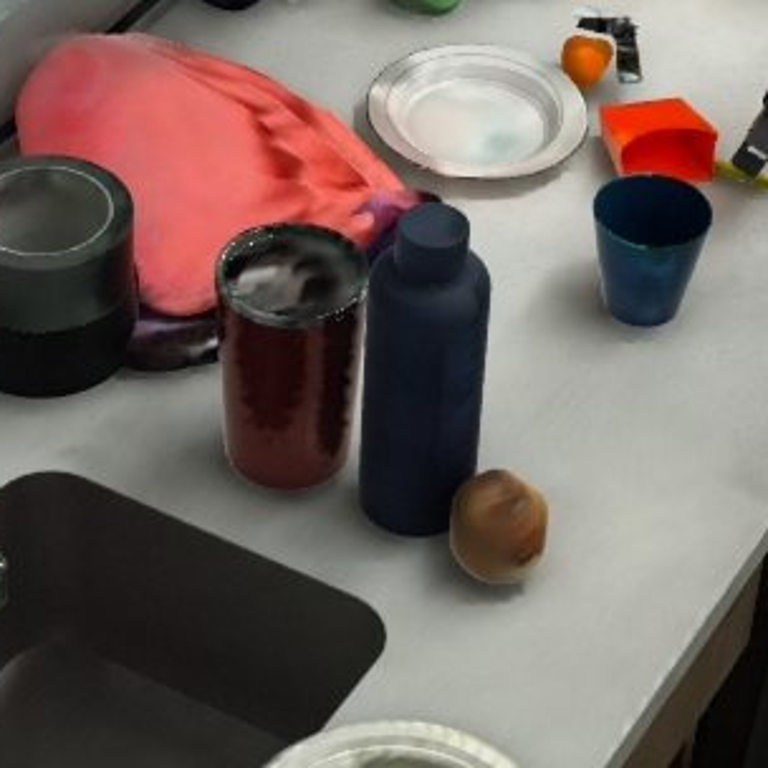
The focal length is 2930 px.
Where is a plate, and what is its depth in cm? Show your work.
Location: (423, 99)
Opposite edges: (366, 111), (585, 111)
Apparent span = 585 - 366 = 219 px
Physical span ≈ 15.6 cm
Depth = focal length × physical span / apparent span = 2930 × 15.6 / 219 = 208.7 cm
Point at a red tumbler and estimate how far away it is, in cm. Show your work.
Location: (284, 423)
Opposite edges: (219, 387), (356, 394)
Apparent span = √((356 - 219)² + (394 - 387)²) = 137 px
Physical span ≈ 8.2 cm
Depth = focal length × physical span / apparent span = 2930 × 8.2 / 137 = 175.4 cm
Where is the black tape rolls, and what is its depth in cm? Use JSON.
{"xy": [79, 360], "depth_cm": 183.0}
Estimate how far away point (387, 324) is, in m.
1.678
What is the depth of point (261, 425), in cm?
176.0
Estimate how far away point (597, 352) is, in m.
1.930
